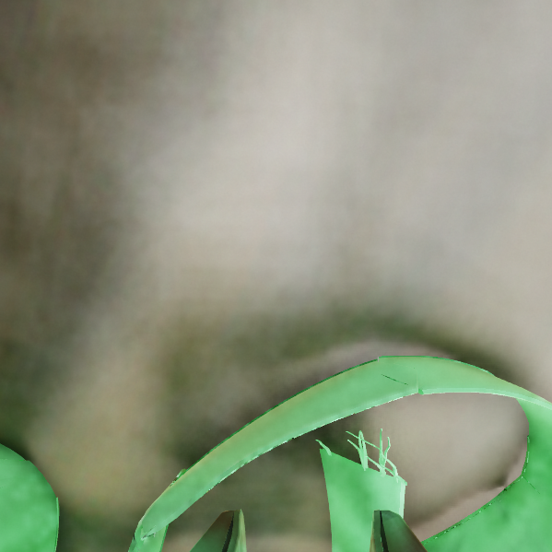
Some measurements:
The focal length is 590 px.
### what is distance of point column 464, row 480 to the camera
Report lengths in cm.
10.5

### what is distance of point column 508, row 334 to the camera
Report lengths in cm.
9.4

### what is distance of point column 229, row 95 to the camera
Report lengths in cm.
8.7

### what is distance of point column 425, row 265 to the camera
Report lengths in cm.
9.2

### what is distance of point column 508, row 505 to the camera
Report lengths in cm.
10.0

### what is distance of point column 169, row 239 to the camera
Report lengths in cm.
9.6

